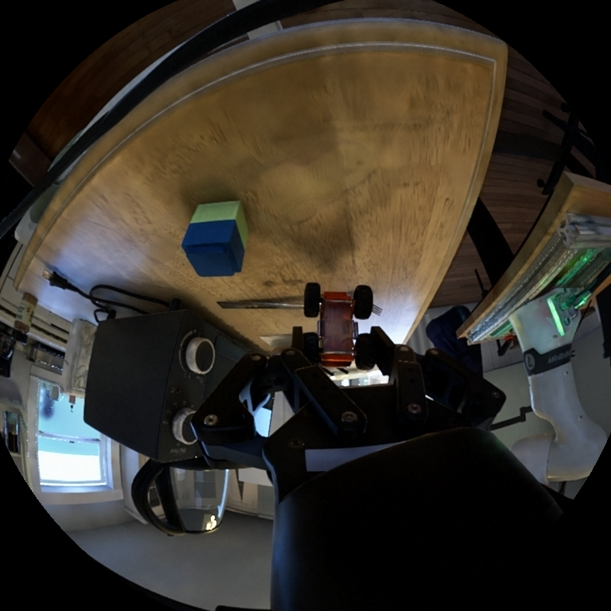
Seen from the wrist camera, the black power cord at (x=58, y=280) is offset from the fingertips by 0.36 meters to the left.
From the wrist cam's viewpoint, getting the tool on the black power cord at (x=58, y=280) means going up.
In the gripper's forward direction, the gap from the tips to the black power cord at (x=58, y=280) measures 0.04 meters.
I need to move sideways to line up with the silver fork at (x=249, y=305), and the move is 0.09 meters to the left.
Measured from the camera, the silver fork at (x=249, y=305) is 0.28 meters away.
